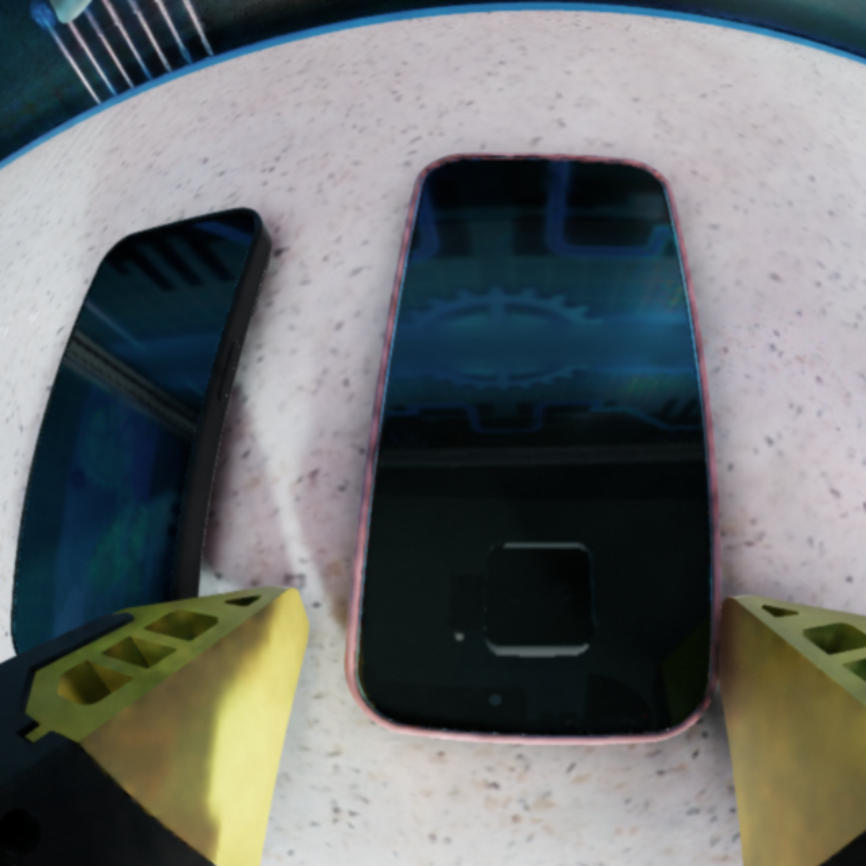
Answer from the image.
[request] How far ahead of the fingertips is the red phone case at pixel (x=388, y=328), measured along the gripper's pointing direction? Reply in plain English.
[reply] Around 3.7 cm to go.
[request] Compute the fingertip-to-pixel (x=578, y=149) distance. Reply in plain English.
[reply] 14.4 cm.
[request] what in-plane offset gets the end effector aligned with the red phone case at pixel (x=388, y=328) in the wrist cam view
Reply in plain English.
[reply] That's 3.0 cm to the left and 5.2 cm up.
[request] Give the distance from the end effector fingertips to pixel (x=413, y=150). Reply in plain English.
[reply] My estimate: 14.8 cm.
